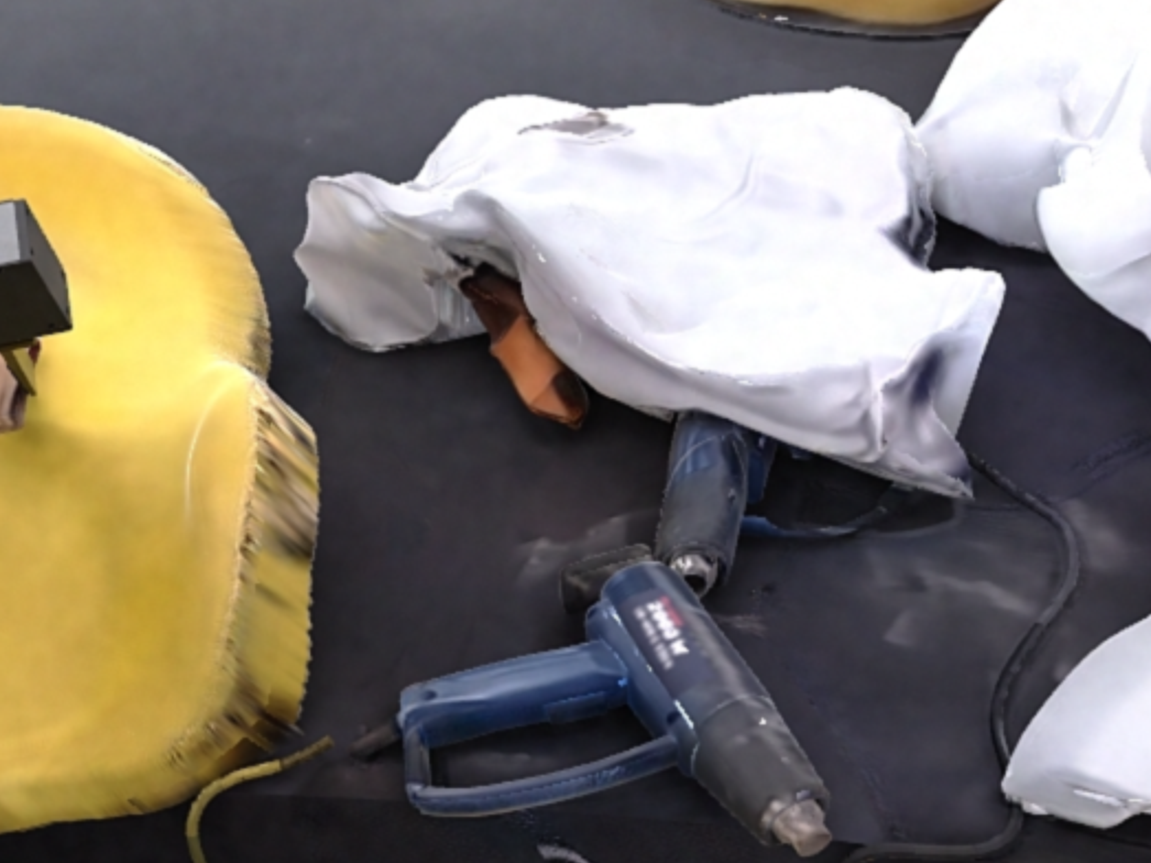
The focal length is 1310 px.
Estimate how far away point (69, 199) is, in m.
1.046
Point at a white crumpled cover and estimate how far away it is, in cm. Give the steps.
Position in the image: (780, 307)
Opposite edges: (310, 184), (999, 310)
Apparent span = √((999 - 310)² + (310 - 184)²) = 700 px
Real span ≈ 54.2 cm
Distance = focal length · real span / apparent span = 1310 · 54.2 / 700 = 101.4 cm
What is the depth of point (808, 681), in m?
0.865
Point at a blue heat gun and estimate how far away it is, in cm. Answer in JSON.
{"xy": [681, 681], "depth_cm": 78.7}
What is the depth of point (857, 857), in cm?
76.5
